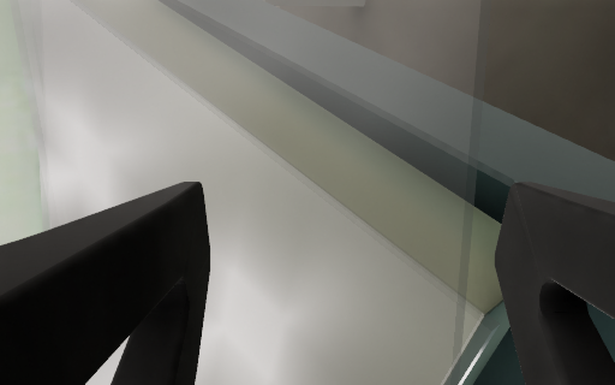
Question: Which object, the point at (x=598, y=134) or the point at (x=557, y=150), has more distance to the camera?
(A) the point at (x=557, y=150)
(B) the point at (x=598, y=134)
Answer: B

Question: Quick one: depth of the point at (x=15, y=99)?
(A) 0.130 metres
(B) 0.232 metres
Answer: B

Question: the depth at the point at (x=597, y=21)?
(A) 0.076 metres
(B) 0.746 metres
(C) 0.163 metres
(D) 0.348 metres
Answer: B

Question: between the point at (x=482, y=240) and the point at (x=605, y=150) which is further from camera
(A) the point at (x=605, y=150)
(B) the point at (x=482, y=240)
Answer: A

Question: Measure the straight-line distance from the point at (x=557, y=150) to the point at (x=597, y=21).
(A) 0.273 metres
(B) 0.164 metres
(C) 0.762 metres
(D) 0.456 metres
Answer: C

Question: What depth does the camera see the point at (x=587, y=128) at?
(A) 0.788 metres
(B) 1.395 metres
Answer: A

